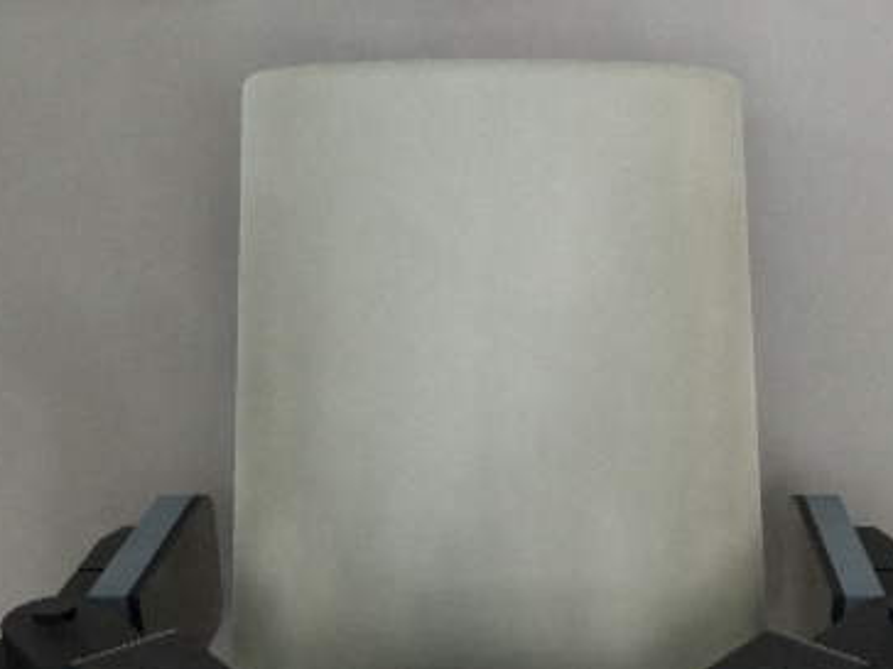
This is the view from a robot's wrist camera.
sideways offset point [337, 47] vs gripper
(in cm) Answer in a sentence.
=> The lateral offset of point [337, 47] from the gripper fingertips is 2.5 centimeters left.
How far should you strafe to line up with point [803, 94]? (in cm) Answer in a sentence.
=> Taken left-right from the claw, point [803, 94] is located 4.6 centimeters right.
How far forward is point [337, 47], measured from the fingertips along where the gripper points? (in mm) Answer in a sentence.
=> Along where the gripper points, the separation between its tips and point [337, 47] is 27 millimeters.
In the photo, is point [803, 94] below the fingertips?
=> No.
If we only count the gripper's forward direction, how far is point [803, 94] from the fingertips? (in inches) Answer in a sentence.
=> Point [803, 94] lies ahead of the gripper tips, along the gripper axis, by 1.0 inches.
